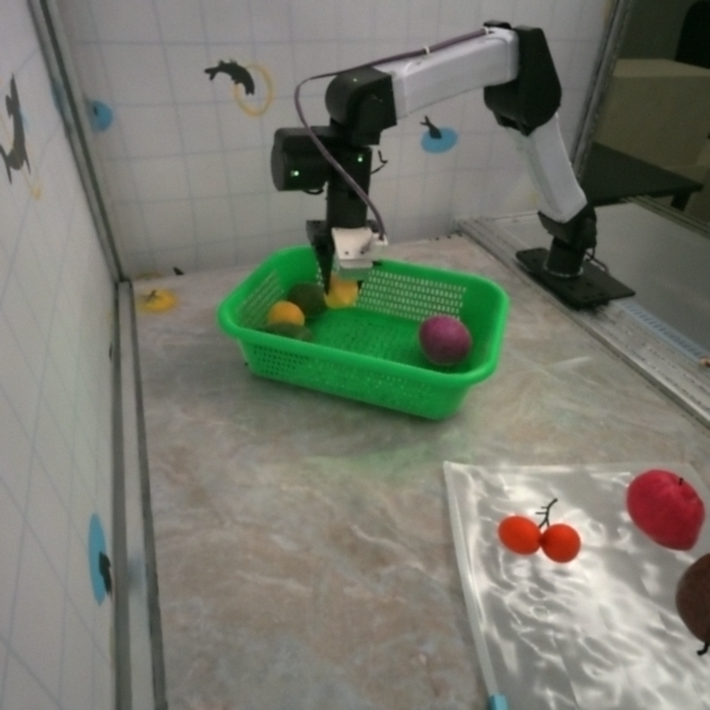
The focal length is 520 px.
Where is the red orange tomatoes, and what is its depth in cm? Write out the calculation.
Pixel: (556, 541)
Opposite edges: (510, 550), (571, 526)
Size in the image = √((571 - 510)² + (550 - 526)²) = 66 px
Real size ≈ 6.4 cm
Depth = focal length · real size / size in the image = 520 · 6.4 / 66 = 50.4 cm
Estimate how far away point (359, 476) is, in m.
0.60
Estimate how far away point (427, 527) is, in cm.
55.0
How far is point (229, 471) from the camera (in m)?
0.60
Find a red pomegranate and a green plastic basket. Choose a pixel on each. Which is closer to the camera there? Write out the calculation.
Red pomegranate: at (655, 517), depth ≈ 51.3 cm
Green plastic basket: at (473, 313), depth ≈ 79.4 cm
Comparison: 51.3 < 79.4
Closer to the camera: red pomegranate
